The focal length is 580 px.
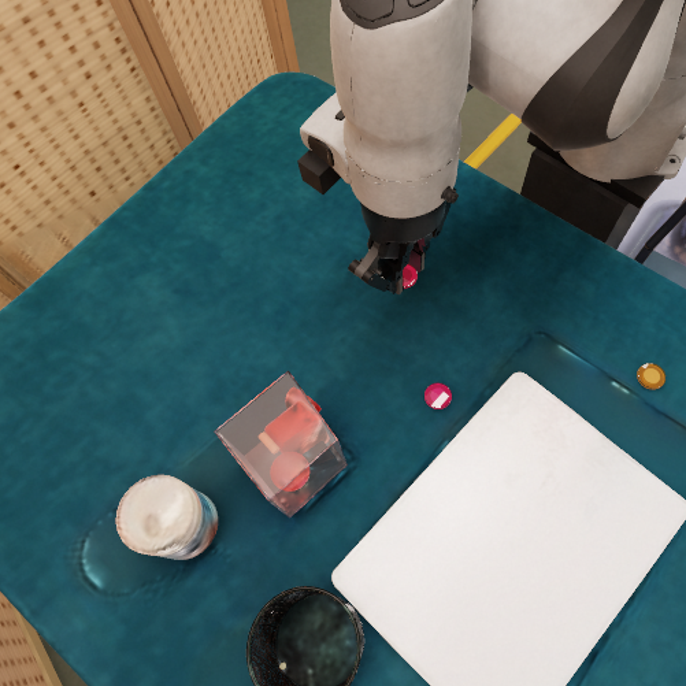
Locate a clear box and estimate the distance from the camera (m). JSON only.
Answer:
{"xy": [269, 452], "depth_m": 0.513}

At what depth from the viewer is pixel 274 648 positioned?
52.5 cm

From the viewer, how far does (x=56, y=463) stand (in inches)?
25.01

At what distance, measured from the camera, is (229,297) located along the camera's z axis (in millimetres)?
703

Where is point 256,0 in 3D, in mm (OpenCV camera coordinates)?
(-204, -819, 1436)

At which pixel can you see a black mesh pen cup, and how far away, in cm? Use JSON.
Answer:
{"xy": [333, 655], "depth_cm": 52.7}

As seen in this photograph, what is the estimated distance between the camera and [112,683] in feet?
1.766

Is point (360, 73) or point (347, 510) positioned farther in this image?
point (347, 510)

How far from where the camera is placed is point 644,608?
51.7cm

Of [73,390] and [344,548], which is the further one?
[73,390]

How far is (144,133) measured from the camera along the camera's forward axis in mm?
1157

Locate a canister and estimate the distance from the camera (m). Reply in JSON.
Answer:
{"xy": [186, 552], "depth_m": 0.549}

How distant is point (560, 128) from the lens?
0.361 metres

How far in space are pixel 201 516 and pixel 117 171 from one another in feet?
2.802

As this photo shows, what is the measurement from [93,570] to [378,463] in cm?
30.3

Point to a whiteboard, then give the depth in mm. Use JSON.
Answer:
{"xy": [442, 570], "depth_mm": 547}

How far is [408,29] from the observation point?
0.314 m

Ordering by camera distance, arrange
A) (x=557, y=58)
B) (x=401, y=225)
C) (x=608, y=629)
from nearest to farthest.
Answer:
1. (x=557, y=58)
2. (x=401, y=225)
3. (x=608, y=629)

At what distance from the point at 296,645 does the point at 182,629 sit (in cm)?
11.1

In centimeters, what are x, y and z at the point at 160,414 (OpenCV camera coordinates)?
(-20.0, 7.9, 64.8)

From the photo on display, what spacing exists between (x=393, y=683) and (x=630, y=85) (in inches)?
20.11
